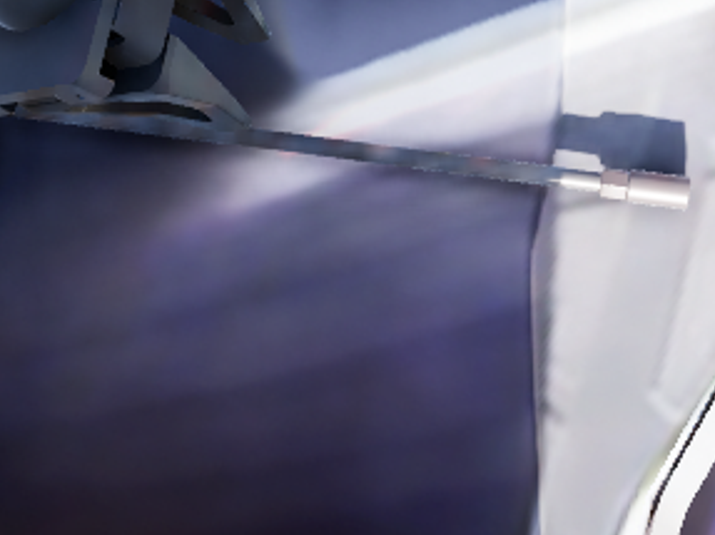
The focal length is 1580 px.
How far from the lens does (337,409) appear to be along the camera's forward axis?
0.619 metres

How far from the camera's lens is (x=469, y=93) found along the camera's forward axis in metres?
0.632

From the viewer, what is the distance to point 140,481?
61.0cm

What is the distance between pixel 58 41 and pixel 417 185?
18.0 centimetres

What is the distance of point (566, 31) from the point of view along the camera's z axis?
62.7cm

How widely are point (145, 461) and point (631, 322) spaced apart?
19.4 cm

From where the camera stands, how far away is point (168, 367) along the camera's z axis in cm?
63.1

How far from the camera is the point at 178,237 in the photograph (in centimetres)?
64.1

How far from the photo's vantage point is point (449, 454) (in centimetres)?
60.9

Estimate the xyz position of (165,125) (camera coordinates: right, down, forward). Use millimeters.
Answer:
(-76, -57, 629)

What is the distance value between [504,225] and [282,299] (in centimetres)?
9.3

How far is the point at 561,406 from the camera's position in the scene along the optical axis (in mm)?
607

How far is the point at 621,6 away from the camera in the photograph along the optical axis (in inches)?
24.56

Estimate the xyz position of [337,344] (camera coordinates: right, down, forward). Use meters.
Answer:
(-0.008, 0.030, 0.624)

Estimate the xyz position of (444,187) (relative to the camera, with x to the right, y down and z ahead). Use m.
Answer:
(0.035, -0.032, 0.628)

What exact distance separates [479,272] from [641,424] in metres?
0.085

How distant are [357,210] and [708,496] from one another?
39.1cm
